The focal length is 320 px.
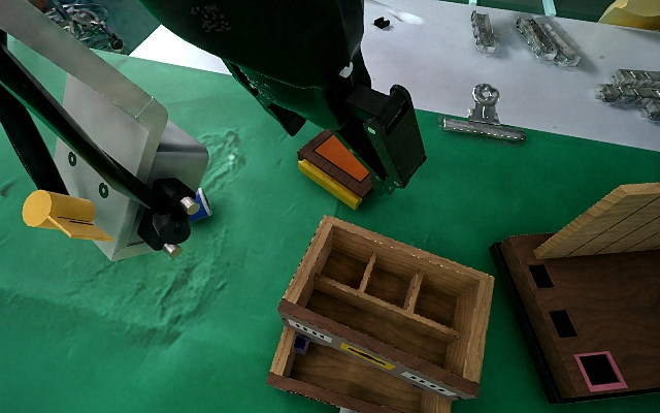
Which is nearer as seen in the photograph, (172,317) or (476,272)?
(476,272)

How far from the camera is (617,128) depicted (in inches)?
18.98

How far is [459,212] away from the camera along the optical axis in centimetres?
25.9

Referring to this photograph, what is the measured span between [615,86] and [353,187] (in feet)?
1.770

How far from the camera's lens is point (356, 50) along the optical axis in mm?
130

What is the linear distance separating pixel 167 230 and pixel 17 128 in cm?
4.2

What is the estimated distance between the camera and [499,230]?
0.822ft

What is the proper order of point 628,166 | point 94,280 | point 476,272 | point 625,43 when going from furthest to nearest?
1. point 625,43
2. point 628,166
3. point 94,280
4. point 476,272

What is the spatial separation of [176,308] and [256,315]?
53mm

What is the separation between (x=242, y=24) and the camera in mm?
92

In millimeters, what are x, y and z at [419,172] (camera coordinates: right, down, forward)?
(77, -29, 279)

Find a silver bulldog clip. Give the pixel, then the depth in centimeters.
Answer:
[483,106], 31.3 centimeters

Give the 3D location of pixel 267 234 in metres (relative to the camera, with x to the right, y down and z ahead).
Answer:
(-0.047, 0.021, 0.244)

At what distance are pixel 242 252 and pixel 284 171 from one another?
79 mm

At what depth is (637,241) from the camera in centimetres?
19.9

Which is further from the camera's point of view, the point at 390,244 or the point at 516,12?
the point at 516,12

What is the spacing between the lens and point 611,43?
0.612m

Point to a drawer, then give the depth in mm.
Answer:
(327, 300), 180 mm

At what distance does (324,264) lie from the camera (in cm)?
19.1
